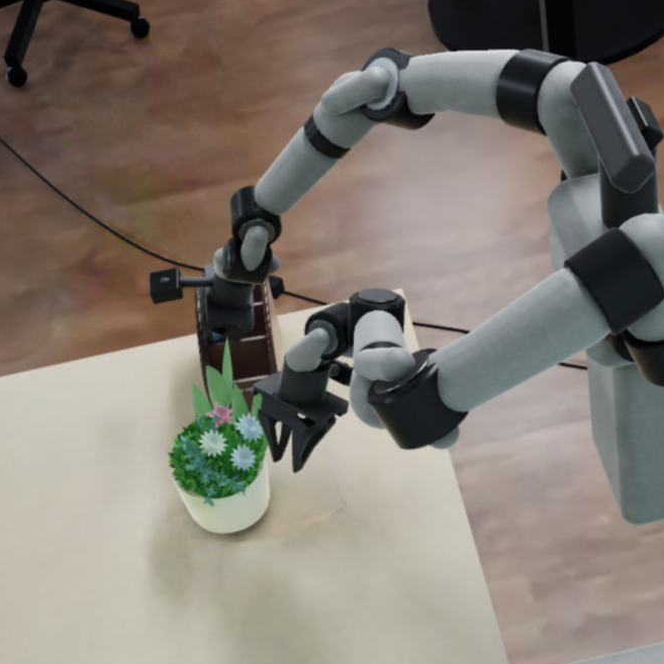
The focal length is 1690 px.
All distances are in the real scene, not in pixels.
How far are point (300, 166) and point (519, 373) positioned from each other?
593 millimetres

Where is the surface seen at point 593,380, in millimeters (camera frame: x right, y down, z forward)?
(307, 57, 1970)

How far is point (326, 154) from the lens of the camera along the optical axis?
208.4cm

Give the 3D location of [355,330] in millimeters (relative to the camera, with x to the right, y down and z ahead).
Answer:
(26, -1, 1873)

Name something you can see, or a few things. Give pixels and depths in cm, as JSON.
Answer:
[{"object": "potted plant", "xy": [212, 468], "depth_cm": 213.4}]

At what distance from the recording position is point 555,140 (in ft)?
6.015

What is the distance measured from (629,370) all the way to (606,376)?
0.214 ft

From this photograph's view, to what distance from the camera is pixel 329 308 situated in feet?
6.405

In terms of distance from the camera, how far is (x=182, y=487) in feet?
7.165

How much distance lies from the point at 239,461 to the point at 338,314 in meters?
0.260

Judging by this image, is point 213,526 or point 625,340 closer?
point 625,340

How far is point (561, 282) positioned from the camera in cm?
159.7

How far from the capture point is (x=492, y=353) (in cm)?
160.1

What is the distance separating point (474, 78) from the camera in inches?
74.11

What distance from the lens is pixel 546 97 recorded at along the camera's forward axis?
70.92 inches

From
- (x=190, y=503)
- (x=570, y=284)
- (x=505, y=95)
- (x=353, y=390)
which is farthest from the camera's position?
(x=190, y=503)

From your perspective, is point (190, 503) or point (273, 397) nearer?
point (273, 397)

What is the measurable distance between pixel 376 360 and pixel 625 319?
24.5cm
